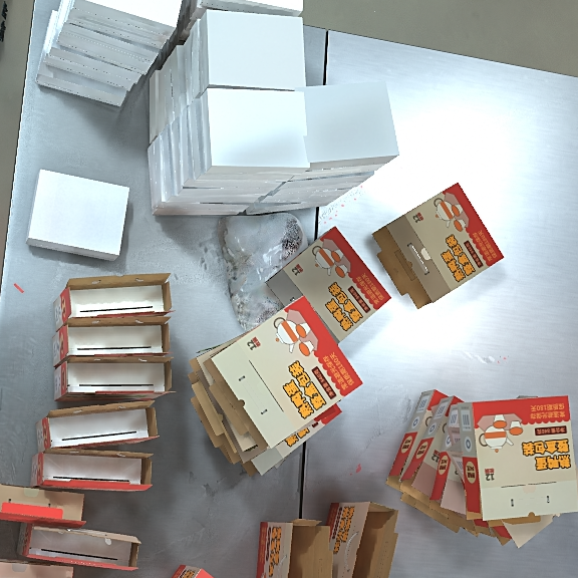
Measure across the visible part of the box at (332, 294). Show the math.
Actual span ≈ 27.7 cm
Edge pixels: (299, 254), (359, 325)
Span in pixels = √((359 - 299)² + (325 - 254)²) = 93 px
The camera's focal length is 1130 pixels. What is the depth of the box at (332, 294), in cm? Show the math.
Distance = focal length · actual span / span in pixels = 1130 · 27.7 / 93 = 336.6 cm
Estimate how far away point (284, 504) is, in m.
3.285
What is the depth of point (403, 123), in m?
3.625
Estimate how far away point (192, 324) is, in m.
3.321
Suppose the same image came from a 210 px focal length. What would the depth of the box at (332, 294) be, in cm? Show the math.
Distance = focal length · actual span / span in pixels = 210 · 27.7 / 93 = 62.5 cm
